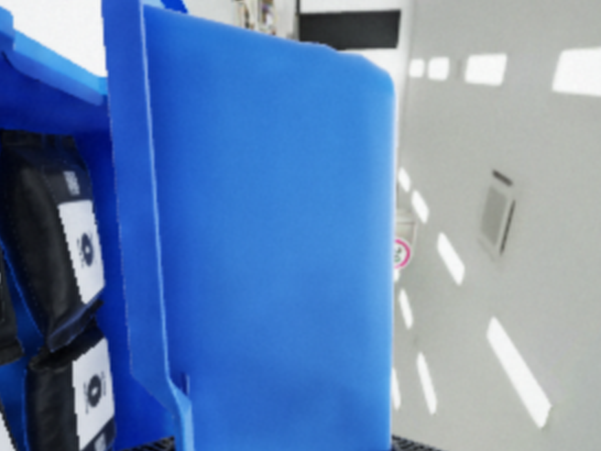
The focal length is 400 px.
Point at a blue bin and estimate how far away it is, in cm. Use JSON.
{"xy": [258, 238], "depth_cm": 11.6}
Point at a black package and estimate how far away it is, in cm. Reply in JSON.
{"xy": [36, 179], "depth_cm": 22.8}
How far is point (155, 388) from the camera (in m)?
0.10
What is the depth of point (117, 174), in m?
0.10
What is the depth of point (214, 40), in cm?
10.8
